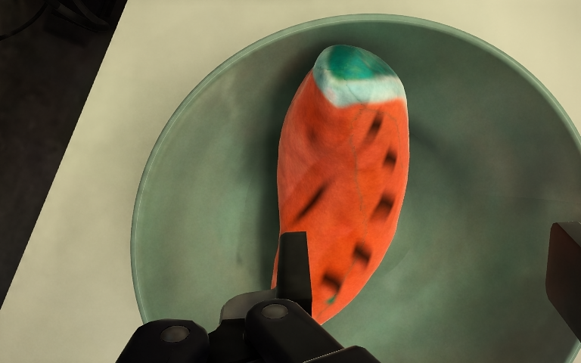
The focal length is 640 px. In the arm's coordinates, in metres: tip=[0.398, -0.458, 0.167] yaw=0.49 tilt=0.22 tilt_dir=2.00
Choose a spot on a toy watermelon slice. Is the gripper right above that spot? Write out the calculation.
Toy watermelon slice: at (349, 91)
Going straight down, the gripper lands at: (380, 203)
Offset right in the image ≈ -0.015 m
Offset up in the image ≈ 0.042 m
Image right, in the arm's axes = (cos(yaw), sin(yaw)) = (cos(0.49), sin(0.49)) = (0.882, 0.471)
Image up, in the arm's axes = (-sin(yaw), cos(yaw)) = (-0.471, 0.882)
Move = offset right · image right + offset up · image up = -0.015 · (0.882, 0.471) + 0.042 · (-0.471, 0.882) = (-0.033, 0.030) m
New position = tip + move = (0.398, -0.458) + (-0.033, 0.030) = (0.365, -0.428) m
Length of the move = √((-0.033)² + 0.030²) = 0.045 m
Lined up (within 0.02 m)? 0.045 ≥ 0.02, so no
